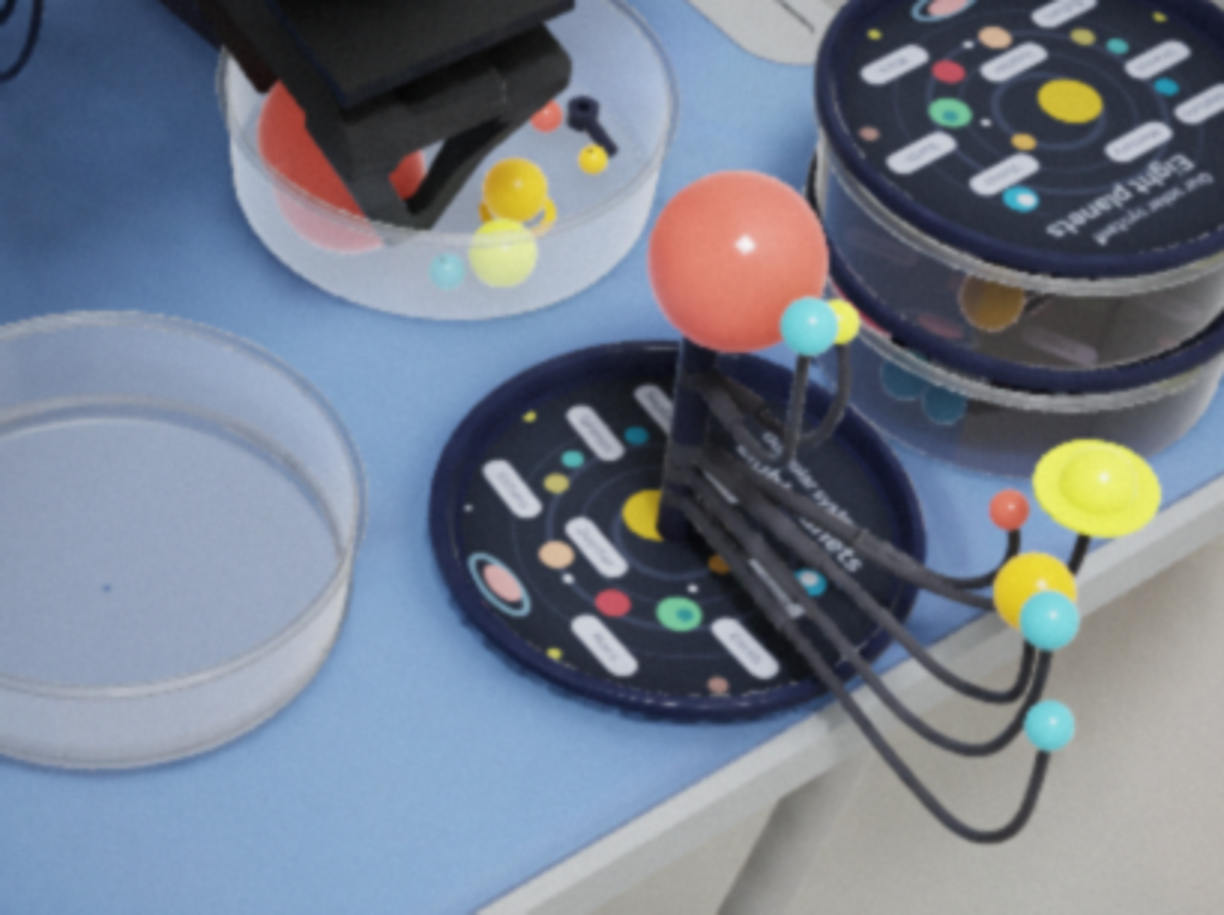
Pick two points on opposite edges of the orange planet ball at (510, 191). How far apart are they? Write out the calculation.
Actual span ≈ 1.8 cm
Edge pixels: (482, 191), (547, 191)
Apparent span = 547 − 482 = 65 px
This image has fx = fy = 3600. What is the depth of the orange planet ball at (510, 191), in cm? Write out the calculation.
Distance = focal length × actual span / apparent span = 3600 × 1.8 / 65 = 99.7 cm
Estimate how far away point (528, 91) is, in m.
0.89
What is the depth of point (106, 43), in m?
1.02
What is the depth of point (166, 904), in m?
0.82
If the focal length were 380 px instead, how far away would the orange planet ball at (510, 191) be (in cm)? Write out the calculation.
Distance = focal length × actual span / apparent span = 380 × 1.8 / 65 = 10.5 cm
